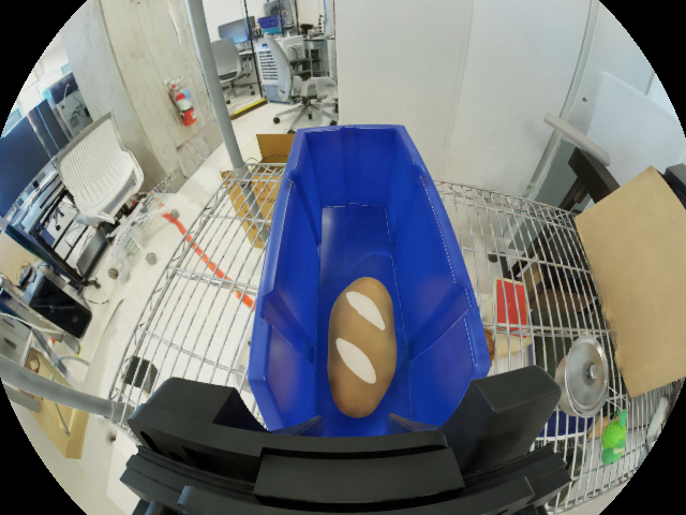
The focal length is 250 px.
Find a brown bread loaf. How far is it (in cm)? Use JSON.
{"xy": [361, 384], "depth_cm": 19.2}
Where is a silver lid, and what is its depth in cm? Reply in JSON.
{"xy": [587, 365], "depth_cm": 17.9}
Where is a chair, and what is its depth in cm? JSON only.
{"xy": [107, 182], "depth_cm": 90.2}
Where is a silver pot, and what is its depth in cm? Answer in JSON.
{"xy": [561, 368], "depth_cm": 20.1}
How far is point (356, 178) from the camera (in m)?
0.338
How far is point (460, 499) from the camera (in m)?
0.018
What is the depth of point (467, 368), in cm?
12.3
